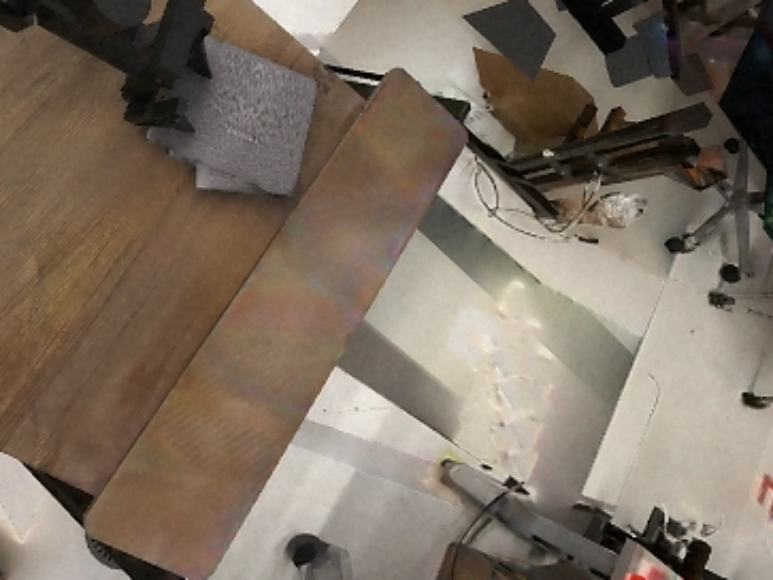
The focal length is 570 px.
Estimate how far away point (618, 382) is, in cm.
205.8
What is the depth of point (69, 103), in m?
0.678
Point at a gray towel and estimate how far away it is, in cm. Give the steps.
Pixel: (243, 118)
Endpoints: (209, 189), (261, 57)
Span in the image = sqrt((261 - 209)^2 + (189 - 57)^2) = 142 px
Real span ≈ 19.4 cm
Depth = focal length * real span / span in the image = 570 * 19.4 / 142 = 77.9 cm
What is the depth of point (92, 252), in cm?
67.9
